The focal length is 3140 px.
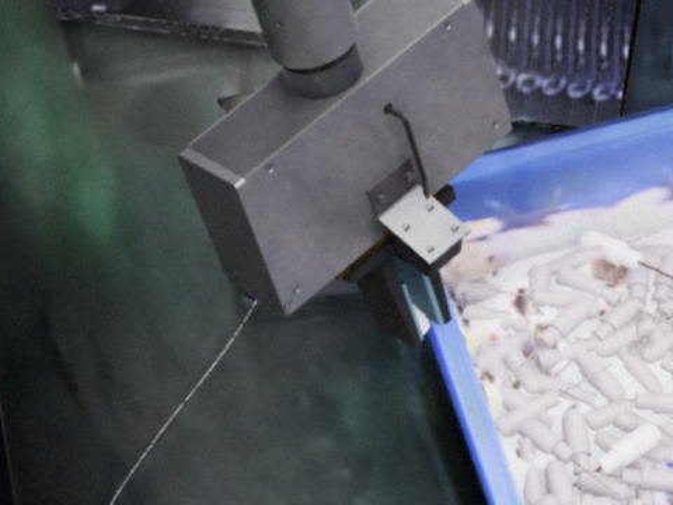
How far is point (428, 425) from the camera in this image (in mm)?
1666

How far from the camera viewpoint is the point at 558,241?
170.2 cm

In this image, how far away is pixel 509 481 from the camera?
1551 mm

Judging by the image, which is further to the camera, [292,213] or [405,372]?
[405,372]

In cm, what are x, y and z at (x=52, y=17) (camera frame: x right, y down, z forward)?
(-16.3, -13.5, 180.1)

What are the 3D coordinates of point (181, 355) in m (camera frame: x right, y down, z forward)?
(-0.083, 0.055, 1.689)

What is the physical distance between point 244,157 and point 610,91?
1.297ft

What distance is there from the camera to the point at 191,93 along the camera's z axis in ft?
5.82

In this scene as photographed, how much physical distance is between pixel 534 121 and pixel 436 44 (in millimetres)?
307

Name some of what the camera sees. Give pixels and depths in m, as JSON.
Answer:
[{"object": "small white cylinder", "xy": [641, 435], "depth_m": 1.623}]

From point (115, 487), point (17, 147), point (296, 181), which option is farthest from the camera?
point (17, 147)

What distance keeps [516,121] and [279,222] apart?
1.194ft

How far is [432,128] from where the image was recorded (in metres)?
1.47

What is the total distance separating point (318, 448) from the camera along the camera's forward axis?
1.66 meters

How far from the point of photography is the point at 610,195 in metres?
1.68

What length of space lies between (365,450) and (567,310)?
0.13 meters

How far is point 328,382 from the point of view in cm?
168.0

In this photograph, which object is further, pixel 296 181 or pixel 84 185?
pixel 84 185
